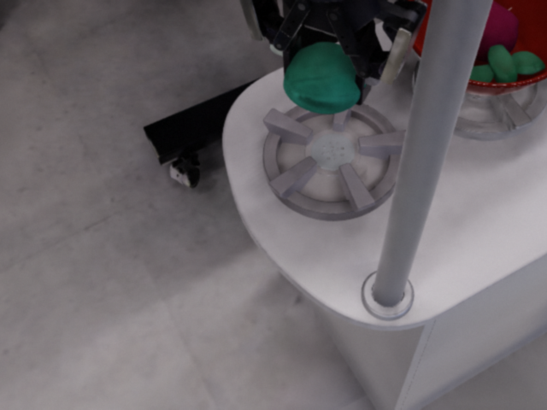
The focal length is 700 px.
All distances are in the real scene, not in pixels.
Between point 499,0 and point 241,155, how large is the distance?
0.297m

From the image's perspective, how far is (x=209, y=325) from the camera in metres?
1.050

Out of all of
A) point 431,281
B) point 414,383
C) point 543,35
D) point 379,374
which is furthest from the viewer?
point 379,374

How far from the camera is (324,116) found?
0.687m

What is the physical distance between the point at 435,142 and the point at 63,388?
2.653 ft

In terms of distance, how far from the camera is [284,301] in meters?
1.062

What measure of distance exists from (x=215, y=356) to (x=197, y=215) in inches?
9.43

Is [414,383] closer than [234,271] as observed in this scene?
Yes

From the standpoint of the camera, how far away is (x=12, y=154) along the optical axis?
1230 millimetres

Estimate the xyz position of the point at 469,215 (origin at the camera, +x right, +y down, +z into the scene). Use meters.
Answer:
(0.175, 0.010, 0.628)

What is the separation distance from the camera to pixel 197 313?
3.481 ft

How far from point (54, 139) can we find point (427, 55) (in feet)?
3.356

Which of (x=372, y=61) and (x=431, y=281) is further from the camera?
(x=431, y=281)

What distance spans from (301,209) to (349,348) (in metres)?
0.375

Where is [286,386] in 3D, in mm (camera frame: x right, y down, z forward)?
(19, 258, 998)

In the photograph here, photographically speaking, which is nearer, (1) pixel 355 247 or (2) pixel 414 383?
(1) pixel 355 247

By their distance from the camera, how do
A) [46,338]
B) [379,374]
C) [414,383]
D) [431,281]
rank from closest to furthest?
[431,281] < [414,383] < [379,374] < [46,338]

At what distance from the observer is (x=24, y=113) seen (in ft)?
4.178

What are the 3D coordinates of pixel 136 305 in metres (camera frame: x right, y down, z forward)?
(-0.210, 0.154, 1.074)

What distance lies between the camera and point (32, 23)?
138.4 cm

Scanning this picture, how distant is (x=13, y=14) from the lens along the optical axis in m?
1.399

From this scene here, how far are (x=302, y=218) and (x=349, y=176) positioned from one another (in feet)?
0.189

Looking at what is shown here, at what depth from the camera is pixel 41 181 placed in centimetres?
119.8
